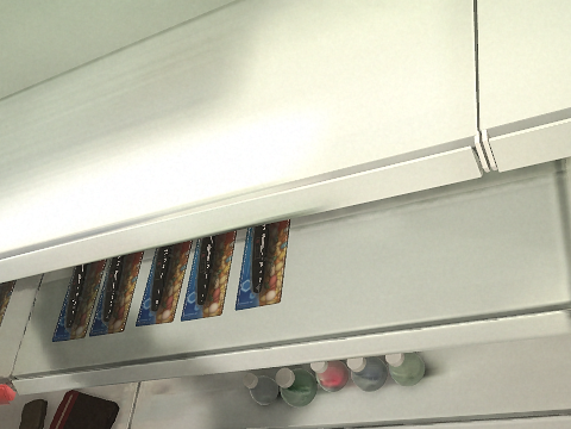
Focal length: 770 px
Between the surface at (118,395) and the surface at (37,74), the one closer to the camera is the surface at (37,74).
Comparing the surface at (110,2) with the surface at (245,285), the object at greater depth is the surface at (245,285).
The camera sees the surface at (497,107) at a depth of 60.4 cm.
